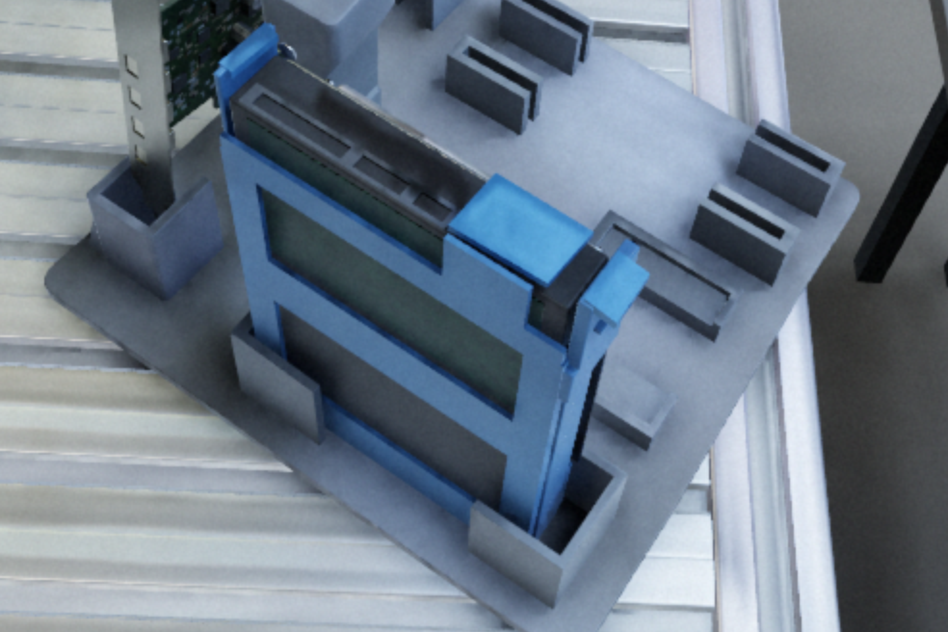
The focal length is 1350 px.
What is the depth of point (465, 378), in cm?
35.4
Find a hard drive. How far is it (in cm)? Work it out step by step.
Location: (476, 330)
Edge pixels: (227, 188), (593, 409)
Span in the image = sqrt((593 - 227)^2 + (409 - 188)^2) = 428 px
Physical span: about 11.3 cm
Depth = focal length * physical span / span in the image = 1350 * 11.3 / 428 = 35.6 cm
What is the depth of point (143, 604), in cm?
41.1
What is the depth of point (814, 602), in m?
0.428
